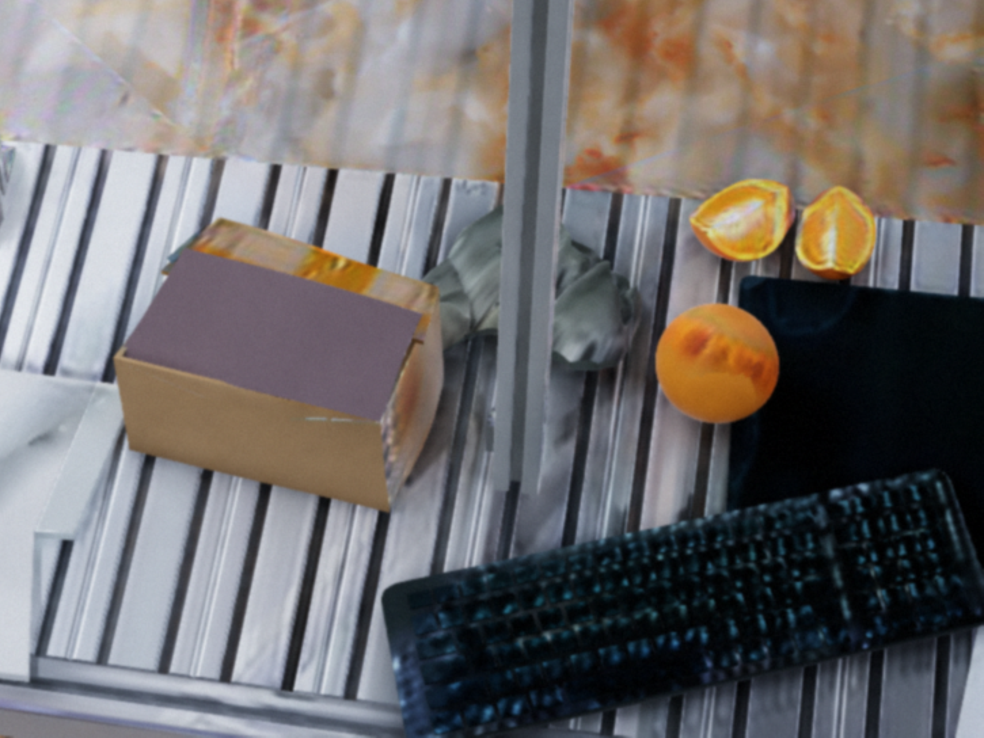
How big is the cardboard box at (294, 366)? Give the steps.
Real size ≈ 20.7 cm
Endpoints: (138, 323), (436, 406)
Apparent size = √((436 - 138)² + (406 - 323)²) = 309 px
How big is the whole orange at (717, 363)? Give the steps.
Real size ≈ 7.9 cm
Endpoints: (655, 363), (779, 363)
Apparent size = 779 - 655 = 124 px
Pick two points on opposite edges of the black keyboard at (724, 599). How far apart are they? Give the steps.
Real size ≈ 37.7 cm
Endpoints: (393, 670), (974, 546)
Apparent size = √((974 - 393)² + (670 - 546)²) = 594 px
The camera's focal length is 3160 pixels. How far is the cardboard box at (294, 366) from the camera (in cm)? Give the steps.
Distance from the camera = focal length · real size / apparent size = 3160 · 20.7 / 309 = 211.7 cm
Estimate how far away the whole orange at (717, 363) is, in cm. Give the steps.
Distance from the camera = focal length · real size / apparent size = 3160 · 7.9 / 124 = 201.3 cm
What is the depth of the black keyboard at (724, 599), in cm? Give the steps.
Distance from the camera = focal length · real size / apparent size = 3160 · 37.7 / 594 = 200.6 cm
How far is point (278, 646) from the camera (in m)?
1.99
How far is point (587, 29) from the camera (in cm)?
227.8
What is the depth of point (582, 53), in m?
2.27
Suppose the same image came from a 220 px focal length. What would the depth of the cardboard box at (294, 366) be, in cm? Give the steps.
Distance from the camera = focal length · real size / apparent size = 220 · 20.7 / 309 = 14.7 cm
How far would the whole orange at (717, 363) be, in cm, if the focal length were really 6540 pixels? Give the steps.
Distance from the camera = focal length · real size / apparent size = 6540 · 7.9 / 124 = 416.7 cm
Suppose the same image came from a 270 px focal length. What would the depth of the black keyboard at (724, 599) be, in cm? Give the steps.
Distance from the camera = focal length · real size / apparent size = 270 · 37.7 / 594 = 17.1 cm
